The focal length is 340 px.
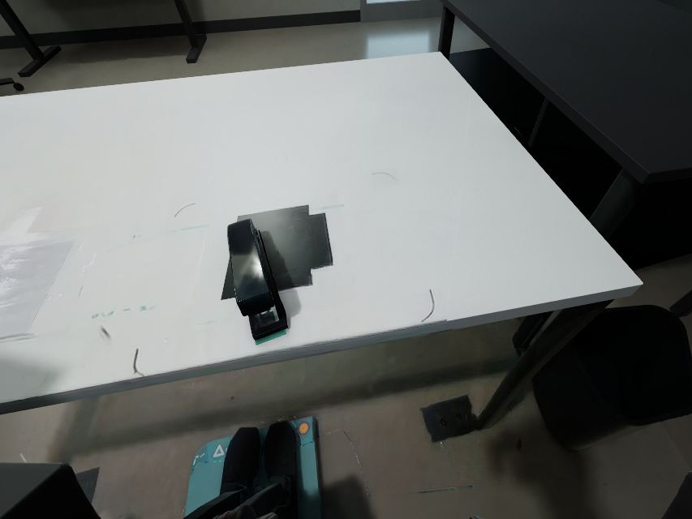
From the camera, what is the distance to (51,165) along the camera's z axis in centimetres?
64.9

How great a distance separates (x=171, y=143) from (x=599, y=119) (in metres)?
0.842

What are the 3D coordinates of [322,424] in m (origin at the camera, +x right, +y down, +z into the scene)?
(-0.066, 0.494, 1.017)

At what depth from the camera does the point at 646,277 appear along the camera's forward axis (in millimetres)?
1236

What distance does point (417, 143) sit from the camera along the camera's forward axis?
61.6 cm

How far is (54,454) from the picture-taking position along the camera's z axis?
1041 millimetres

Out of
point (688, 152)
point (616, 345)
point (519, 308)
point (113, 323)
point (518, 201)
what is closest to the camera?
point (519, 308)

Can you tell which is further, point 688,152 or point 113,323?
point 688,152

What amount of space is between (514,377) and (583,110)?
57.3cm

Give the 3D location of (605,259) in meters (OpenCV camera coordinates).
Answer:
(0.339, 0.001, 0.416)

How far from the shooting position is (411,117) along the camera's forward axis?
67.9 centimetres

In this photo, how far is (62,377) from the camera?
380mm

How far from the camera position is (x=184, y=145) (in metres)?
0.664

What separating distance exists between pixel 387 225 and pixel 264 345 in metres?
0.235

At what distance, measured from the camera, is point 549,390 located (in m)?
0.911

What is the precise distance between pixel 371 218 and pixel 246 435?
779 millimetres

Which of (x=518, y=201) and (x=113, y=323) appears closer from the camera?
(x=113, y=323)
